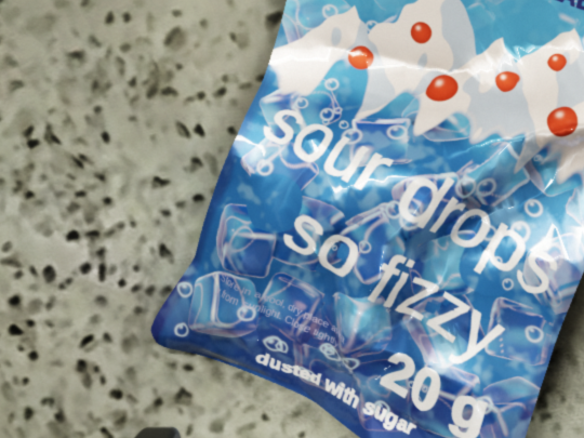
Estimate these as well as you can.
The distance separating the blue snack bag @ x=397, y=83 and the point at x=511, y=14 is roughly 3 centimetres.
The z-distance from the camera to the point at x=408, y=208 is 21 centimetres.
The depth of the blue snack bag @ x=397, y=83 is 23 centimetres.
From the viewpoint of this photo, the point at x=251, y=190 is 23 centimetres away.
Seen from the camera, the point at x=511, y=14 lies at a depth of 22 centimetres.
